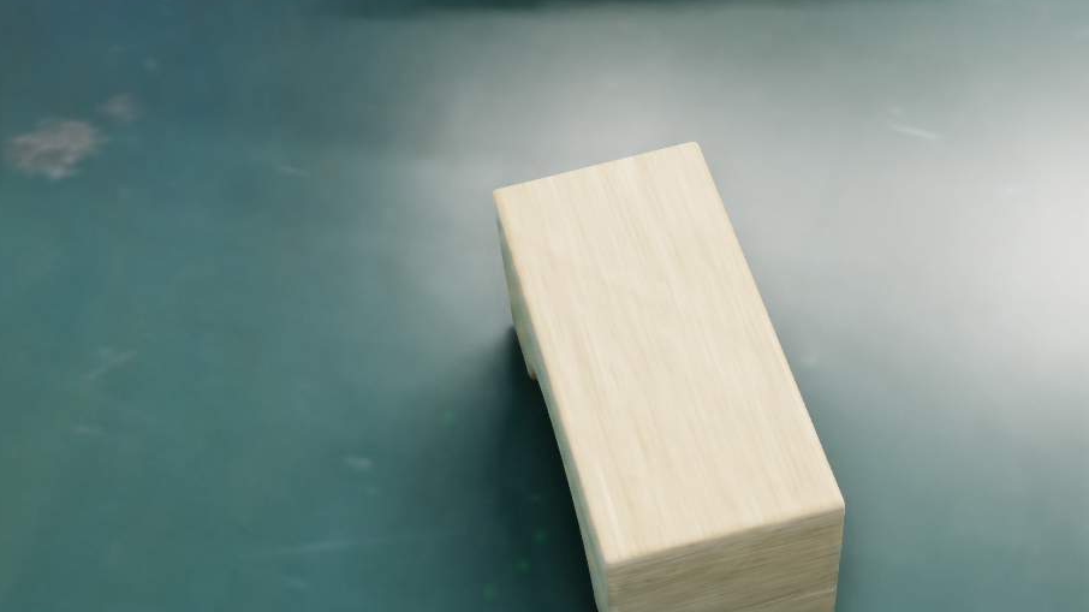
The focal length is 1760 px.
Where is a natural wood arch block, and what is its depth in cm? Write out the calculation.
Position in the image: (662, 286)
Opposite edges: (555, 436), (789, 368)
Span in pixels = √((789 - 555)² + (436 - 368)²) = 244 px
Actual span ≈ 2.9 cm
Distance = focal length · actual span / span in pixels = 1760 · 2.9 / 244 = 20.9 cm
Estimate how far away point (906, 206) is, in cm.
26.1
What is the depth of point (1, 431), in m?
0.26
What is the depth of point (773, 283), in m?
0.26
